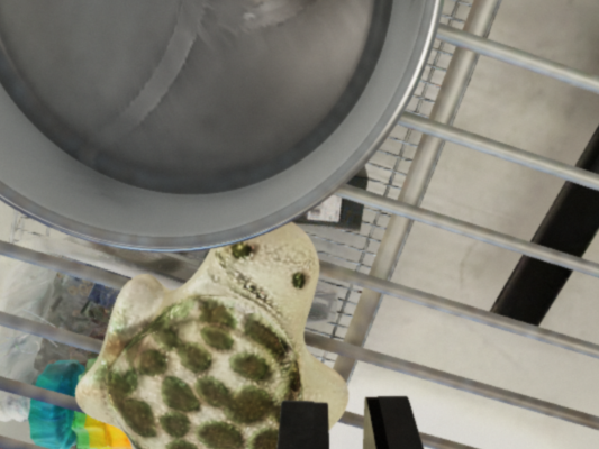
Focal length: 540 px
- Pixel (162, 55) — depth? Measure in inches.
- roughly 4.6 in
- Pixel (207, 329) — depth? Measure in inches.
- roughly 4.3 in
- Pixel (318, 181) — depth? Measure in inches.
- roughly 3.9 in
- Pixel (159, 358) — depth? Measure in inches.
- roughly 4.3 in
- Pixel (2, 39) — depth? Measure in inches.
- roughly 4.6 in
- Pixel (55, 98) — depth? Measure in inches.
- roughly 4.8 in
